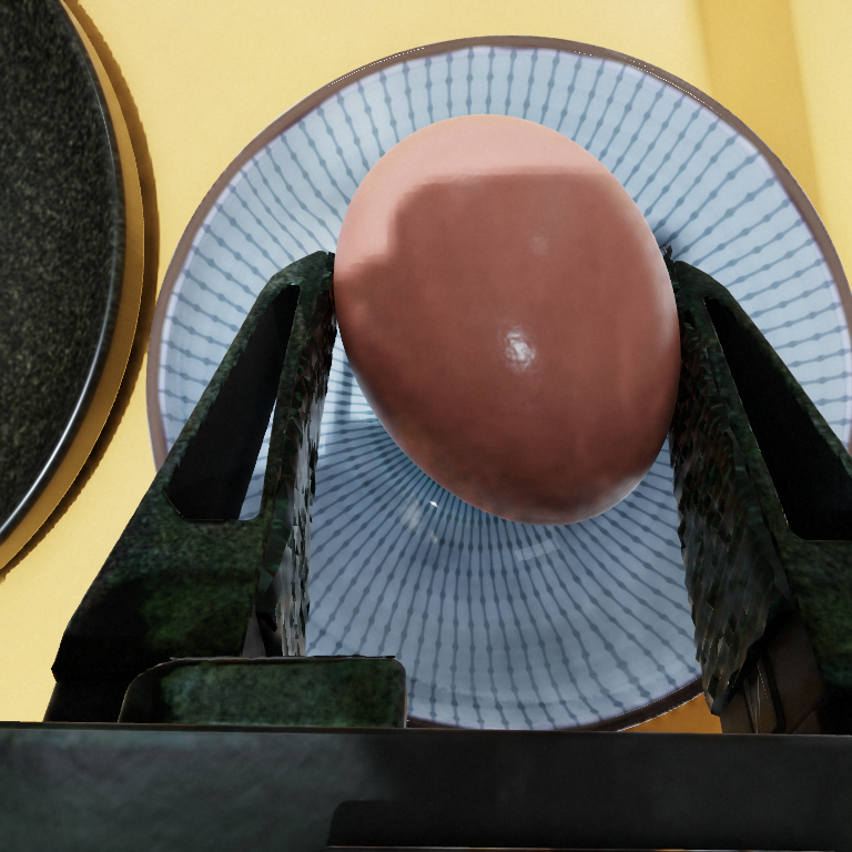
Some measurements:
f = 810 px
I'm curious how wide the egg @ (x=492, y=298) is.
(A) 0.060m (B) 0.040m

(B) 0.040m

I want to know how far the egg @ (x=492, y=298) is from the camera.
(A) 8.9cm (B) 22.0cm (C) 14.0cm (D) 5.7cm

(A) 8.9cm

